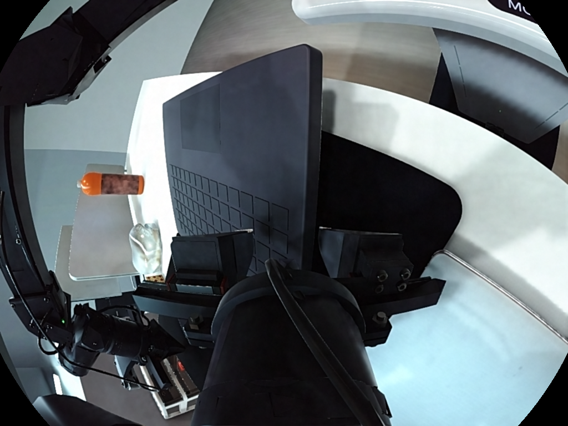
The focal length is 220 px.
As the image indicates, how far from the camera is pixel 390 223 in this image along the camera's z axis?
0.507 ft

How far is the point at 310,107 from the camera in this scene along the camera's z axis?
0.400ft

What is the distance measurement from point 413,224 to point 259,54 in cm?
180.7

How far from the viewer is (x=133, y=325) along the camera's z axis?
0.23 metres

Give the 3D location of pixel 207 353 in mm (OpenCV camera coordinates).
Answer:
(-121, 220, 279)

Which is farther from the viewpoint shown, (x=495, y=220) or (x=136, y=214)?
(x=136, y=214)

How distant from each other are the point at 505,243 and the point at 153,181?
834 millimetres

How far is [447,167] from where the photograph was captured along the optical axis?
0.13 meters

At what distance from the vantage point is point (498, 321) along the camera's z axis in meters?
0.08

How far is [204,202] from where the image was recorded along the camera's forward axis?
266 mm

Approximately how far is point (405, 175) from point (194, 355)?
1.293 feet

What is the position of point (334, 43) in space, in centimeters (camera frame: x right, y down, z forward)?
(28.8, -97.2, 96.4)

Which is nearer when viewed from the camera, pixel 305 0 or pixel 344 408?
pixel 344 408

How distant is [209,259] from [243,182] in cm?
9.9

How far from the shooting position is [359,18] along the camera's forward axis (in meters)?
0.18

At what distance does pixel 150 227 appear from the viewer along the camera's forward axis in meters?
0.59

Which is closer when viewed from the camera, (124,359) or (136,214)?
(124,359)

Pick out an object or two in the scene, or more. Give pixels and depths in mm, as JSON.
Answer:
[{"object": "orange bottle", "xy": [126, 182], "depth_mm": 711}]
